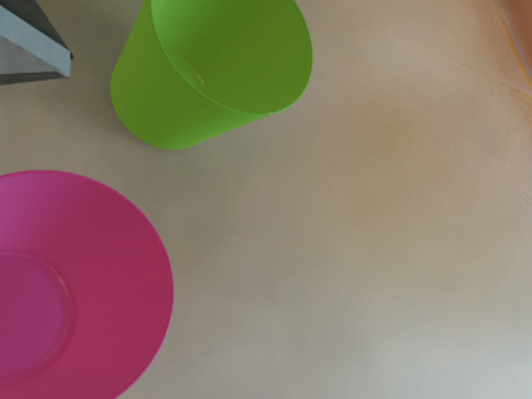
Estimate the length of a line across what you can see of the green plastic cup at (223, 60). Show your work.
True size ≈ 7.8 cm
Edges: (135, 23), (302, 94)
Size in the image = √((302 − 135)² + (94 − 23)²) = 181 px
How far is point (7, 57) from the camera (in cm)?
12.8
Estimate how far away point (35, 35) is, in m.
0.128
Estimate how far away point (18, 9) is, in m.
0.124
